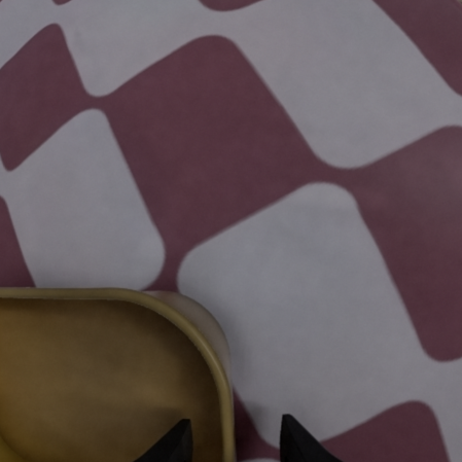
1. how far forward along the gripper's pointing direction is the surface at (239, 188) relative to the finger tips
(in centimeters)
About 3.8 centimeters.
